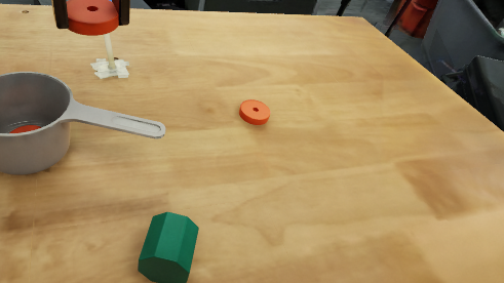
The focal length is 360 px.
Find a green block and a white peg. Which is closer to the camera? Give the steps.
Green block: at (172, 236), depth ≈ 26.3 cm
White peg: at (110, 66), depth ≈ 46.1 cm
Depths: 26.3 < 46.1
Closer to the camera: green block
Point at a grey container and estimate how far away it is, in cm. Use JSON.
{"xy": [30, 149], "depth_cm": 30.0}
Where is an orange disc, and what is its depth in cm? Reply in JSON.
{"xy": [81, 10], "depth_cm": 24.0}
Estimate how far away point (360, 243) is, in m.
0.331
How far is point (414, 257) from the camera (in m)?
0.329
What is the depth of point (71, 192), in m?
0.320
